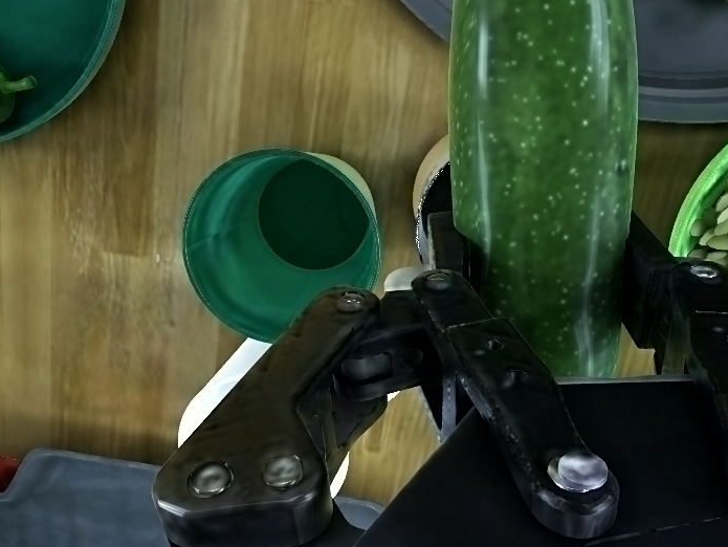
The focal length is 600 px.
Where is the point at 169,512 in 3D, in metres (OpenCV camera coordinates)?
(-0.026, 0.031, 0.080)

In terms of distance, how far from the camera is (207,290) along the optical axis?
0.788 feet

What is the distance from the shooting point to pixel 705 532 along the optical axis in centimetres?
7.3

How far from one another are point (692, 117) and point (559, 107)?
180 millimetres

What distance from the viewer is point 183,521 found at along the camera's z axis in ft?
0.261

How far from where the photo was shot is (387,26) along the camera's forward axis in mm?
280

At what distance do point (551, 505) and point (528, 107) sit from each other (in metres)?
0.085

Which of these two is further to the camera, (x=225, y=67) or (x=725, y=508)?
(x=225, y=67)

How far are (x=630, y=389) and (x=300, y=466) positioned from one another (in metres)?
0.053

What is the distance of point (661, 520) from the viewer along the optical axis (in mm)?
75

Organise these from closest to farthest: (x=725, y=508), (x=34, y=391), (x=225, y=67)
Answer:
(x=725, y=508), (x=225, y=67), (x=34, y=391)

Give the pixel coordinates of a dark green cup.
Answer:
[267, 236]

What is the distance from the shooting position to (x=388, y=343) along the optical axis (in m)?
0.122

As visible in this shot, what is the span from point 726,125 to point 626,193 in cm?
18.3

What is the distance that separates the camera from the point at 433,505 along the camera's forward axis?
7.9 centimetres

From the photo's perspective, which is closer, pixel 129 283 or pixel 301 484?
pixel 301 484

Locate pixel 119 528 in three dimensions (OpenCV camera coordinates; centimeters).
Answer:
(-13.7, 14.4, 34.6)

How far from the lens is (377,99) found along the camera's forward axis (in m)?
0.289
